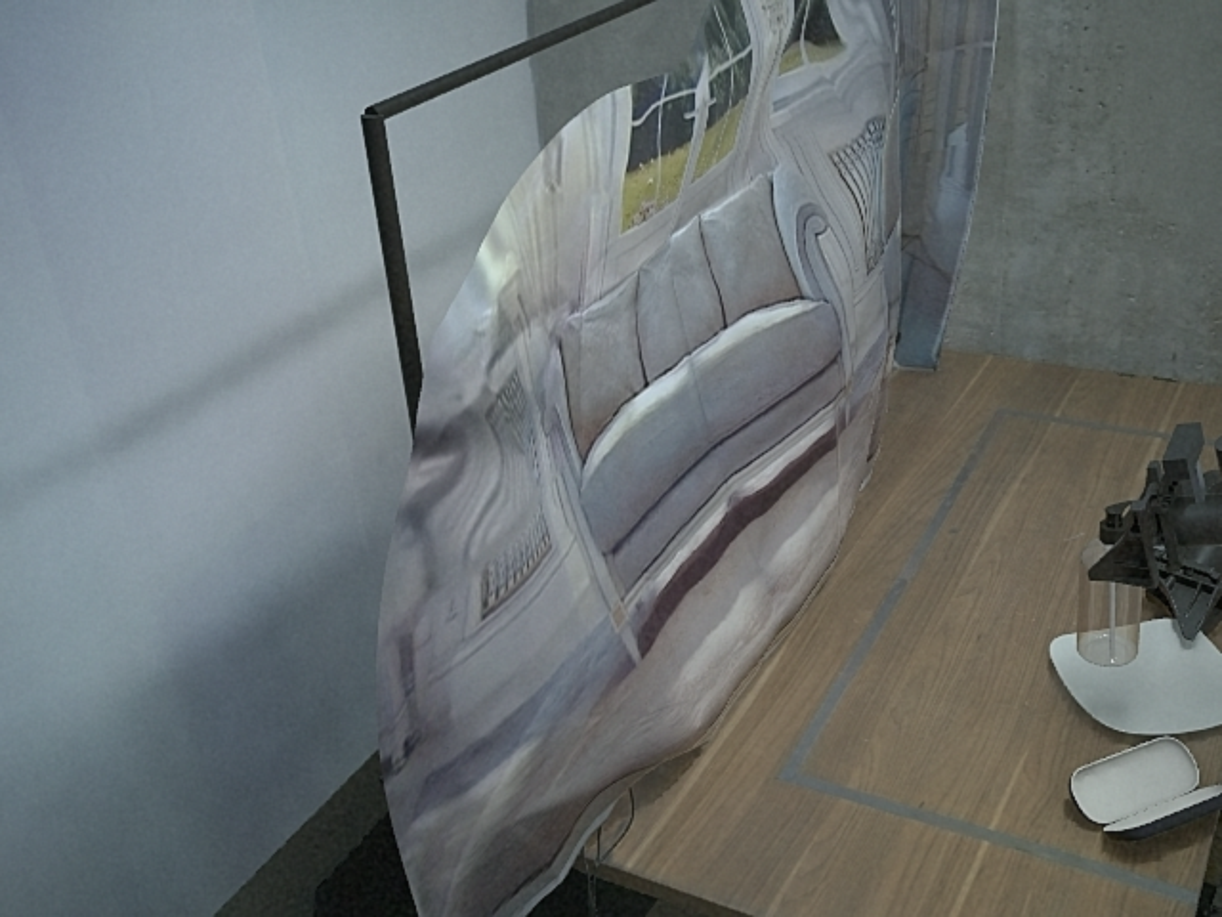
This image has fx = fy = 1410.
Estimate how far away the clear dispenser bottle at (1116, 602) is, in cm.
152.4
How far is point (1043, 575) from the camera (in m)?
2.019
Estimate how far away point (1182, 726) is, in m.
1.690
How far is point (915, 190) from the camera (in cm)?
244.1
